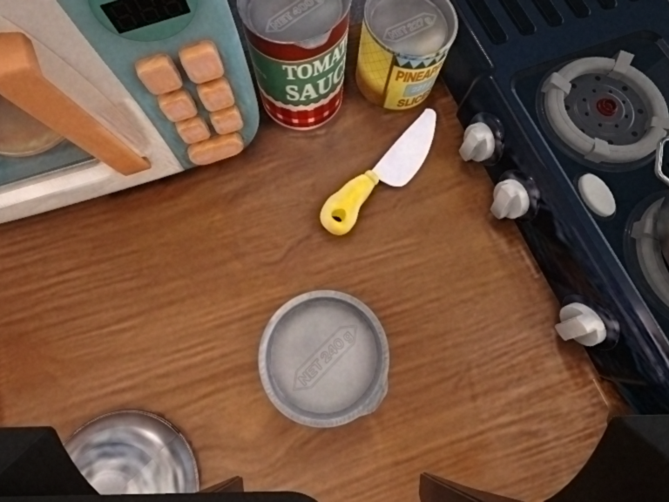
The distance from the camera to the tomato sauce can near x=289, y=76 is 0.209 metres.
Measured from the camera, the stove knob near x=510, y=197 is 0.227 metres away.
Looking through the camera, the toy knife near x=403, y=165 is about 0.256 metres away.
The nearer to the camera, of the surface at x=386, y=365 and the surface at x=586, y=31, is the surface at x=386, y=365.
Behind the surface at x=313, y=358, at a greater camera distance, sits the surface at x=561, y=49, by 0.067 metres.
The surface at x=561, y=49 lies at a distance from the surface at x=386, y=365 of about 0.253 metres.
